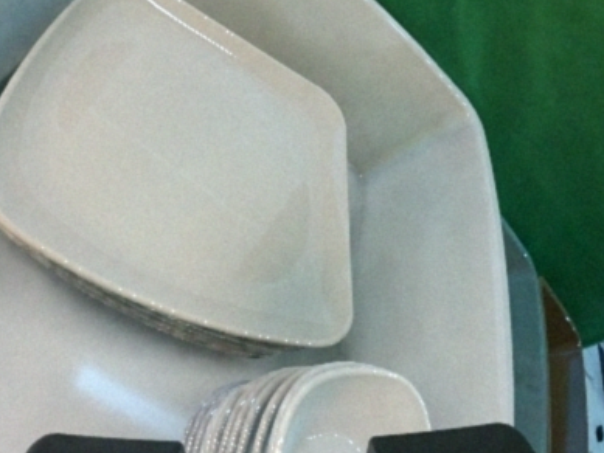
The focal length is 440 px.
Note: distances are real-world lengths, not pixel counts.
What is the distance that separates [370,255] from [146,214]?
23.9 cm

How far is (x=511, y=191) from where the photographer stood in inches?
21.56

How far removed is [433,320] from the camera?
31.4 cm

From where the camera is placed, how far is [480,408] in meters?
0.245

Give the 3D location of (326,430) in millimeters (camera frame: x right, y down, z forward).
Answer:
(14, 105, 210)

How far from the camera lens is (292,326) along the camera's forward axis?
9.62 inches

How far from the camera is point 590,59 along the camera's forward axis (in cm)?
38.8

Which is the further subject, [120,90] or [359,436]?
[120,90]

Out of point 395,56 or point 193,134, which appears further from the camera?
point 395,56

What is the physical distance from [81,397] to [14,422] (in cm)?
4.2

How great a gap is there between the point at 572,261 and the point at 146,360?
0.635m

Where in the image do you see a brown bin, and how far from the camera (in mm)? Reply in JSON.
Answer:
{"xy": [559, 408], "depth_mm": 602}

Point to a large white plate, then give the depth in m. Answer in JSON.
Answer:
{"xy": [115, 90], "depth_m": 0.241}

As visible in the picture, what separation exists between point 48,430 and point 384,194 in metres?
0.367

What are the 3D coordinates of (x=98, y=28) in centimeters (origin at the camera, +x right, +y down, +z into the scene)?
(-12.9, -13.3, 24.8)

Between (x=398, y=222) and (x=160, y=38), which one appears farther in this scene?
(x=398, y=222)

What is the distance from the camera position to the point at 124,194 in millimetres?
217

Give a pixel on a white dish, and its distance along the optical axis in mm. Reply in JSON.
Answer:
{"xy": [331, 365], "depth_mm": 198}

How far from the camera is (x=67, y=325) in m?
0.220

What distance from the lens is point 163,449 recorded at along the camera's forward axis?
4.3 centimetres
